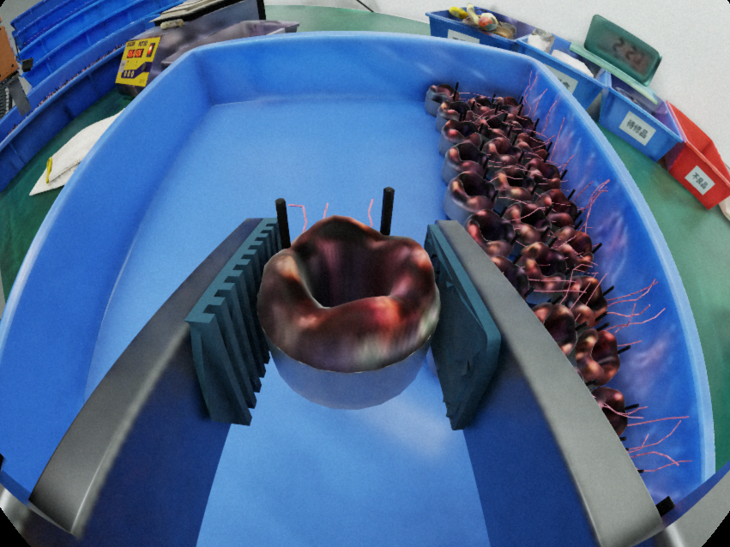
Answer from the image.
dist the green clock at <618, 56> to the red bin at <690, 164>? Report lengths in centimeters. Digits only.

21.9

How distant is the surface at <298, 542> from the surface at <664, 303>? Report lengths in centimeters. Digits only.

22.8

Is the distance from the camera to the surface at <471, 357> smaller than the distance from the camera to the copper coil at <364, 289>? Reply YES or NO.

YES

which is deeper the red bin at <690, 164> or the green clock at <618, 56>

green clock

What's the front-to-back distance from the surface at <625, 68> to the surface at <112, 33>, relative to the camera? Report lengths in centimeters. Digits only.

15.2

